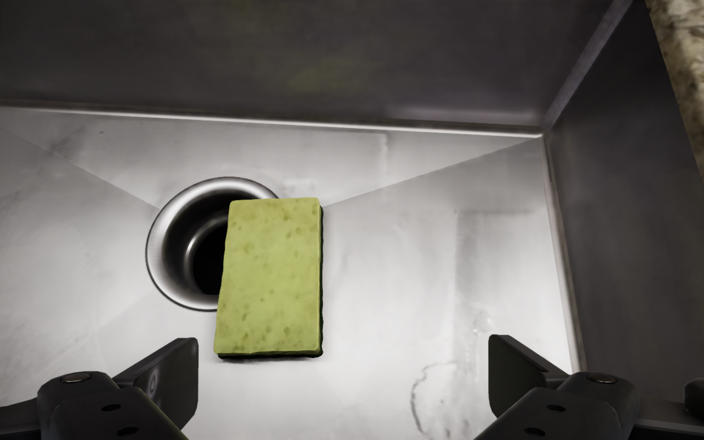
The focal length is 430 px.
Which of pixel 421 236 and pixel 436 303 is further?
pixel 421 236

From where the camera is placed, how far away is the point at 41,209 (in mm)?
344

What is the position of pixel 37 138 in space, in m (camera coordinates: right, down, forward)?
(-0.274, -0.071, 0.373)

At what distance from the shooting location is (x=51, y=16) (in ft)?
0.974

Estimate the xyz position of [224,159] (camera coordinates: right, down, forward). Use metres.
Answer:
(-0.109, -0.051, 0.364)

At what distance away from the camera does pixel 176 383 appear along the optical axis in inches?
4.31

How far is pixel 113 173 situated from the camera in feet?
1.179

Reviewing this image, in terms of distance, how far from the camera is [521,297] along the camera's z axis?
1.006ft

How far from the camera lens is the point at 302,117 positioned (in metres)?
0.373

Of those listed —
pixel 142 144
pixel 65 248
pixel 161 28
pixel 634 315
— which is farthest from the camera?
pixel 142 144

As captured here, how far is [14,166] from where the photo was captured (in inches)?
14.20

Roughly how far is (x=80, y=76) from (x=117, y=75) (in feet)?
0.111

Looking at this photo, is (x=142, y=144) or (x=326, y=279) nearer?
(x=326, y=279)

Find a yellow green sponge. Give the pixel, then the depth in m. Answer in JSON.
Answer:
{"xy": [289, 270], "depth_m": 0.302}

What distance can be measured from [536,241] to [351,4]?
0.215 m

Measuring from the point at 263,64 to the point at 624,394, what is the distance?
0.311 metres

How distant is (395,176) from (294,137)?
94 millimetres

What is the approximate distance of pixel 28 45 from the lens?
0.322m
